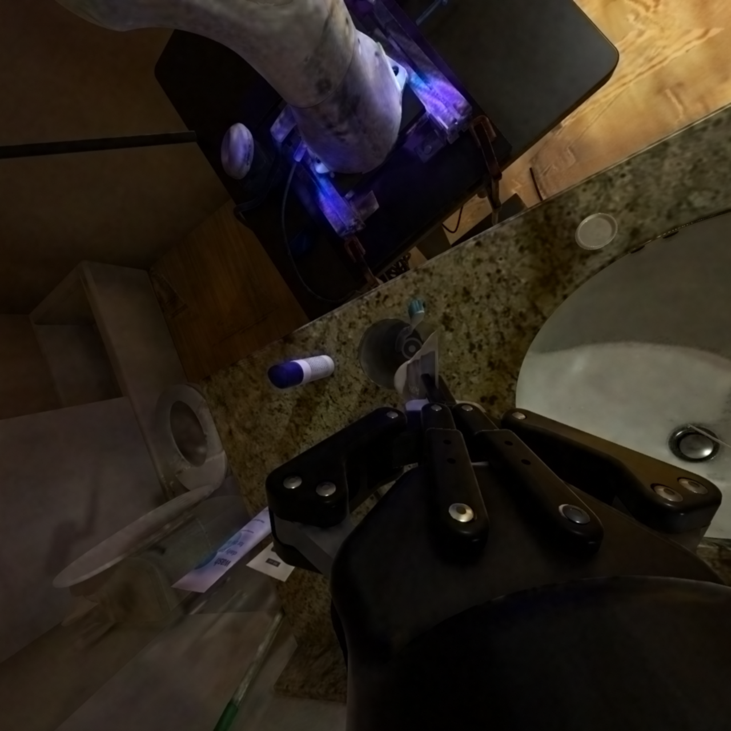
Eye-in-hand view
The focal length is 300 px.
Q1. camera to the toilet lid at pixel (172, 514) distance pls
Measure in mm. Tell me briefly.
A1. Looking through the camera, the toilet lid at pixel (172, 514) is about 1113 millimetres away.

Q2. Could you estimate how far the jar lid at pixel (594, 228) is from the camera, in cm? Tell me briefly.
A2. The z-distance from the camera to the jar lid at pixel (594, 228) is 33.7 centimetres.

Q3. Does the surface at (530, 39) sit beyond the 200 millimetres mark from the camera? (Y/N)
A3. Y.

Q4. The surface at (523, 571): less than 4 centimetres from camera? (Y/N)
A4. N.

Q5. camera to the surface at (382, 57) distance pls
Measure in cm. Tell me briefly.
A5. The camera sees the surface at (382, 57) at a depth of 38.6 centimetres.

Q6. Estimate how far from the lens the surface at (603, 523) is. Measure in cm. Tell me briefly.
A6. The surface at (603, 523) has a depth from the camera of 7.3 centimetres.

